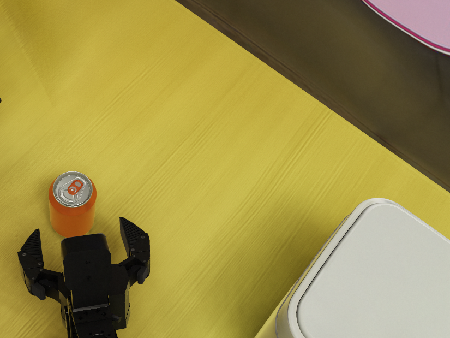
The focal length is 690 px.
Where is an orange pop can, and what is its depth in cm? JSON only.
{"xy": [73, 187], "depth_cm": 95.1}
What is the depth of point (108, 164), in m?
1.096
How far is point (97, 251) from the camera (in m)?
0.690
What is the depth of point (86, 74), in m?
1.164
